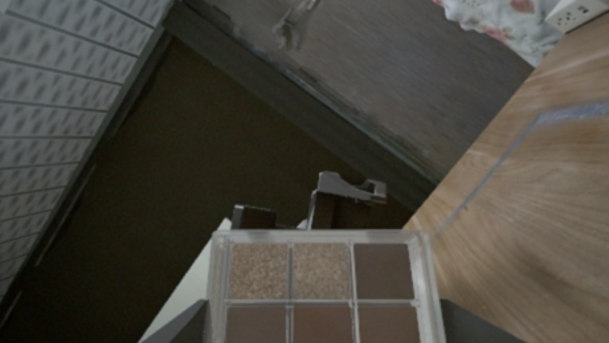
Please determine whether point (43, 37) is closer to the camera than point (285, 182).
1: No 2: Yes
2

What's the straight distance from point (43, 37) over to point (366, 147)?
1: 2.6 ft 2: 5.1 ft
2

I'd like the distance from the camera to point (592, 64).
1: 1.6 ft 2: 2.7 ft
1

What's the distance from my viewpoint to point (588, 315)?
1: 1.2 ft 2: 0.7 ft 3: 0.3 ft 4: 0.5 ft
2

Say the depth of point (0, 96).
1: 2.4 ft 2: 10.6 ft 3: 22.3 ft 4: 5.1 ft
4

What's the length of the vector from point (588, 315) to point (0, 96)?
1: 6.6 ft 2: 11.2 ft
1

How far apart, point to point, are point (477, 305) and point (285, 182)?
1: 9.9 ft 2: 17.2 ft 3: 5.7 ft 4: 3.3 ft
3

